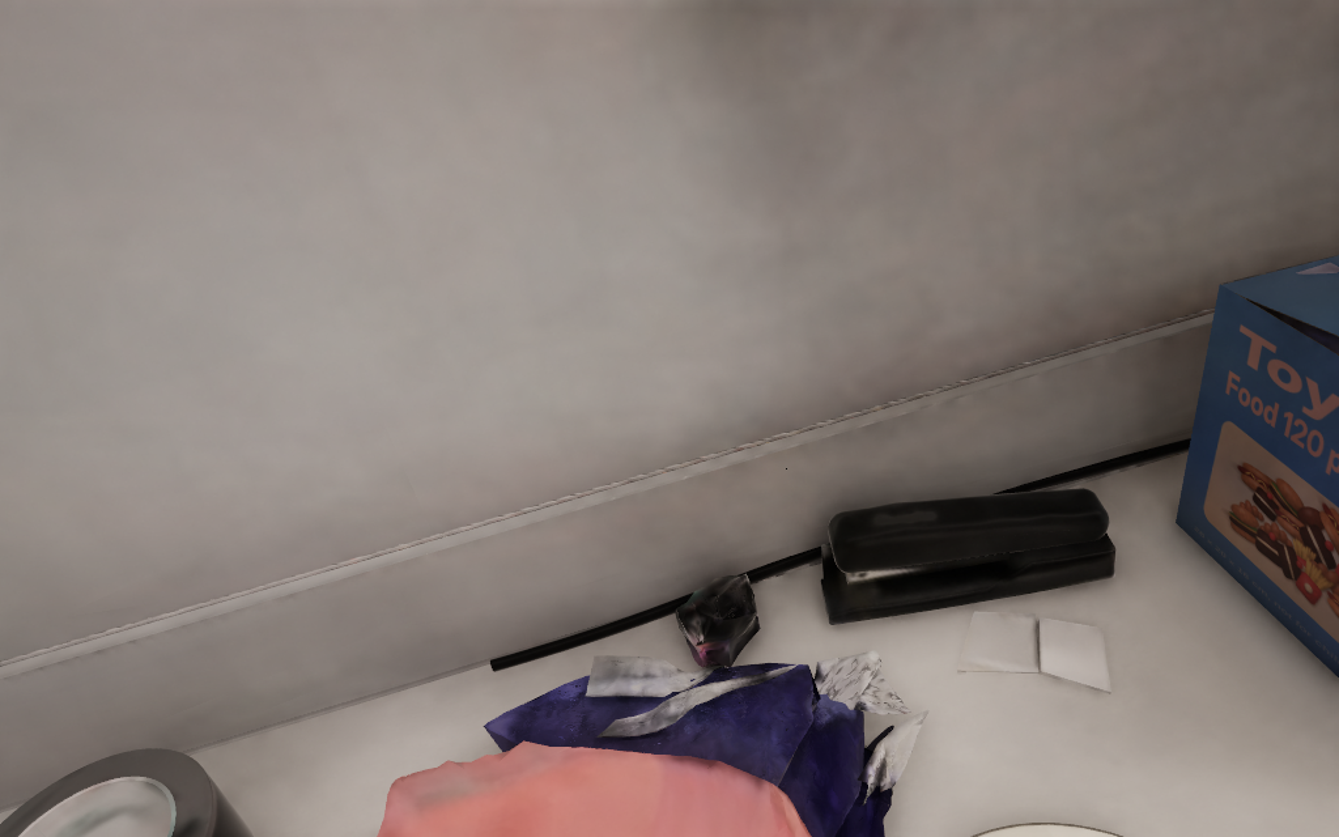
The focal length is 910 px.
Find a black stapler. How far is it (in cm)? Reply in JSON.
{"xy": [921, 536], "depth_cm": 51.0}
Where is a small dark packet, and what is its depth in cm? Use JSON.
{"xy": [711, 615], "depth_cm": 51.2}
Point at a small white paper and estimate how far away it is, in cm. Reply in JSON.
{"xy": [995, 632], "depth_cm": 50.7}
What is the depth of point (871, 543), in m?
0.511
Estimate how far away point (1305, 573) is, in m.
0.450
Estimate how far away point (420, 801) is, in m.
0.363
